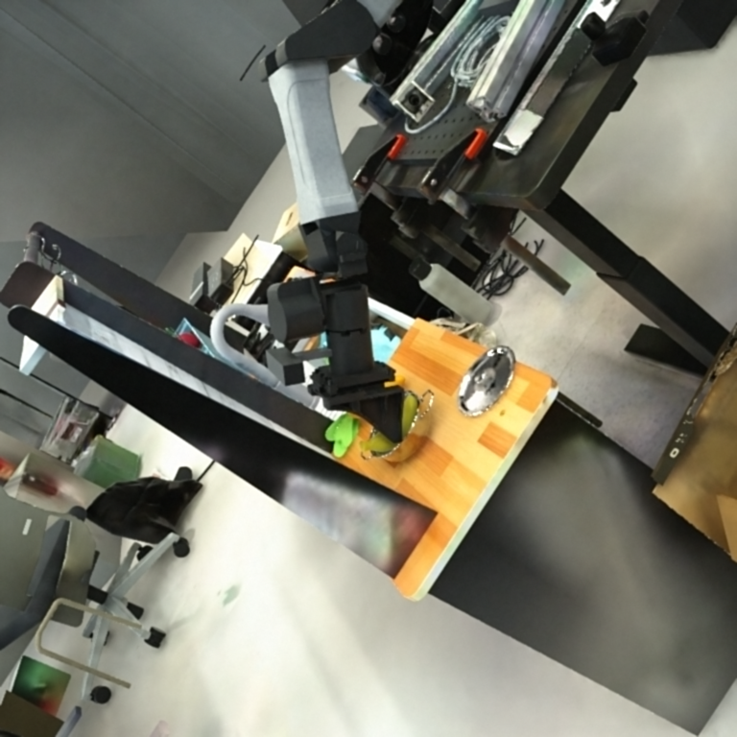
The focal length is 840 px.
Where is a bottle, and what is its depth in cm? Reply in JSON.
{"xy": [477, 311], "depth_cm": 226.2}
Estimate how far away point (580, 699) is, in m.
1.40
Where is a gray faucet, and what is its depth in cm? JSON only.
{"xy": [254, 368], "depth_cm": 138.1}
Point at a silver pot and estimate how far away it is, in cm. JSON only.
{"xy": [403, 448], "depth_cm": 106.9}
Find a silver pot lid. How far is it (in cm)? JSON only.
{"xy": [490, 365], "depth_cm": 104.1}
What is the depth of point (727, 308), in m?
1.59
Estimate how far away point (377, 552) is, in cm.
95.7
